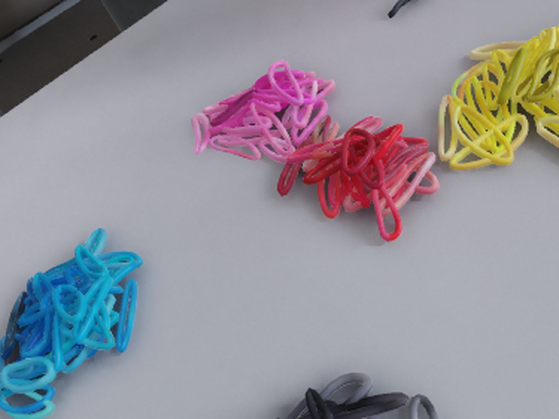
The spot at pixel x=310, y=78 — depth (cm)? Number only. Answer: 21.1
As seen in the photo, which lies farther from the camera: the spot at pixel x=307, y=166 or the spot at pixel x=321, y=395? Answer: spot at pixel x=307, y=166
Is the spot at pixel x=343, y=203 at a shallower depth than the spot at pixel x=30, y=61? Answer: Yes.
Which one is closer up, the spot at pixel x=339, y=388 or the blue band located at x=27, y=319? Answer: spot at pixel x=339, y=388
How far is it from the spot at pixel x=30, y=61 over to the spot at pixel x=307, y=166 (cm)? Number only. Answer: 67.4
